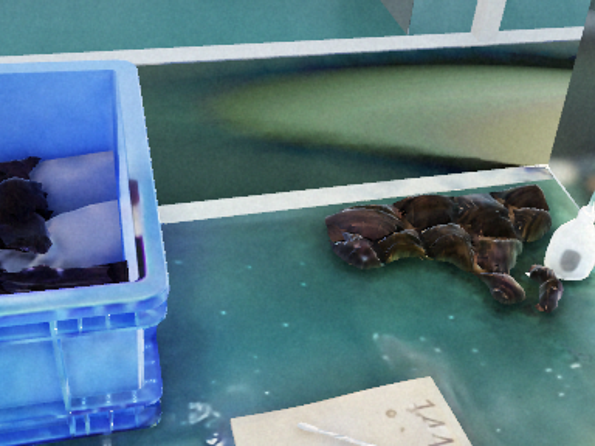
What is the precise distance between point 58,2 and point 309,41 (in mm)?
366

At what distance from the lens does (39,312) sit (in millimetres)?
504

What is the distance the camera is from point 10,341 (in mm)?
517

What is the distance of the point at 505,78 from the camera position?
1100 millimetres

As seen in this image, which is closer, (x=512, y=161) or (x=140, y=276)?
(x=140, y=276)

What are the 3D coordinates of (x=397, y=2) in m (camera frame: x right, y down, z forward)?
(0.150, -0.332, 1.190)

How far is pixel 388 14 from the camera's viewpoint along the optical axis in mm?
1218

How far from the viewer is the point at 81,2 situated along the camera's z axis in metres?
1.164

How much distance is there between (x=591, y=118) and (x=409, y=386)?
36.6cm

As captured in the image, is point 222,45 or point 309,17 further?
point 309,17

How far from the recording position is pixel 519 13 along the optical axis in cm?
126.3

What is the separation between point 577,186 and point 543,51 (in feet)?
1.219

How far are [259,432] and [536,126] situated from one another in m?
0.591

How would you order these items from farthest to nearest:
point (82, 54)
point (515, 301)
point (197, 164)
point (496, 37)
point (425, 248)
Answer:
1. point (496, 37)
2. point (82, 54)
3. point (197, 164)
4. point (425, 248)
5. point (515, 301)

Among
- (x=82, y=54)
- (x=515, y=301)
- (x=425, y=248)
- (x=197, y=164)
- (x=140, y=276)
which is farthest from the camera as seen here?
(x=82, y=54)

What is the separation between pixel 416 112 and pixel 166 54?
34.0cm

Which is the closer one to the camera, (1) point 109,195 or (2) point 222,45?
(1) point 109,195

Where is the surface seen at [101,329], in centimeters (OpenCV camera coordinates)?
(-12.9, 7.0, 53.0)

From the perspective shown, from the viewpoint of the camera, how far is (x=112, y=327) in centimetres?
53.2

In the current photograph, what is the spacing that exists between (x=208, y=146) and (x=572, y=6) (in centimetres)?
72.6

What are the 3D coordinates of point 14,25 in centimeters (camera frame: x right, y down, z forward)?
(-38.2, -26.7, 109.5)

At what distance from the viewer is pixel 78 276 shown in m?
0.643

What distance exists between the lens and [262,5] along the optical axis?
1206 millimetres
